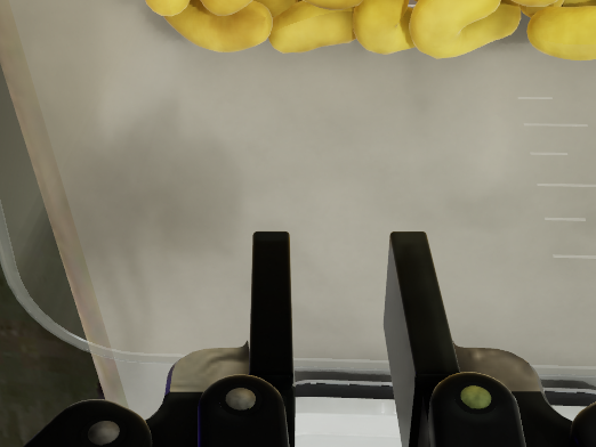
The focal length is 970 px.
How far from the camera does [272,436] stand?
12.7 centimetres

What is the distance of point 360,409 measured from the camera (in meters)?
0.37

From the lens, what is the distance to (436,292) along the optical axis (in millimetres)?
157

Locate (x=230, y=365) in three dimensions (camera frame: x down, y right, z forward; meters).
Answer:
(0.021, -0.010, 0.147)

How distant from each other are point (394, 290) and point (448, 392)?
1.32 inches

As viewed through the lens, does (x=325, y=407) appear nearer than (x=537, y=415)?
No

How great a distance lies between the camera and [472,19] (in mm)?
259

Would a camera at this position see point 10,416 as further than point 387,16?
Yes

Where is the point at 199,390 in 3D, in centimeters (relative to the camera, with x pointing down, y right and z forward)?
(2.4, -1.4, 14.2)

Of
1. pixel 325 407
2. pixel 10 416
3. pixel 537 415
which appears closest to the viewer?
pixel 537 415

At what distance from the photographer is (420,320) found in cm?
15.1

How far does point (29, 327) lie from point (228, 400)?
1.39 m

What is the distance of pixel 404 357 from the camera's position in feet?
0.50

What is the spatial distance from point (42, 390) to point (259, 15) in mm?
1377

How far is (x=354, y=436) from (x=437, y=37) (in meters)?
0.18

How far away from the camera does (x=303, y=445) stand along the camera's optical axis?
386mm

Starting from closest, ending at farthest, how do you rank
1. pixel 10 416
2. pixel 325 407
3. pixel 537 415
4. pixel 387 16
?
pixel 537 415, pixel 387 16, pixel 325 407, pixel 10 416

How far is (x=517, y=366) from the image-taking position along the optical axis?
0.15 m

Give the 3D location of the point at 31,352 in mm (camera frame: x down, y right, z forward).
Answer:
(199, -410, 1493)

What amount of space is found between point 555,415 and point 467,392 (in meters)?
0.01

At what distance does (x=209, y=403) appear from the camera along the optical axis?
0.434ft

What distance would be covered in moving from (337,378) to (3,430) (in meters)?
1.33

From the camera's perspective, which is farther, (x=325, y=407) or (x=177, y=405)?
(x=325, y=407)
